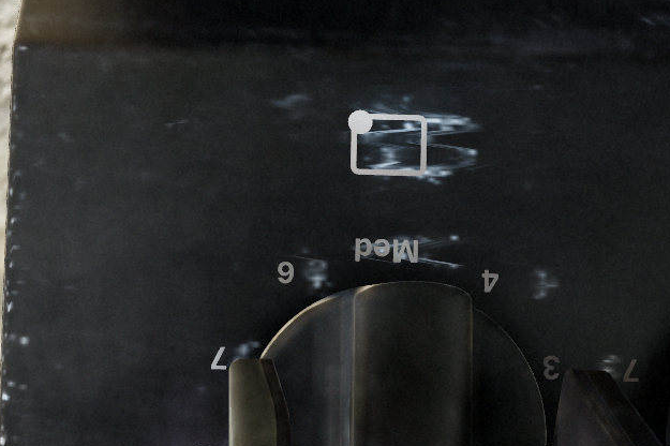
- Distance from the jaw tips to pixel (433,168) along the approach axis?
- 4.6 cm.
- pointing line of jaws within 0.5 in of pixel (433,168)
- No.
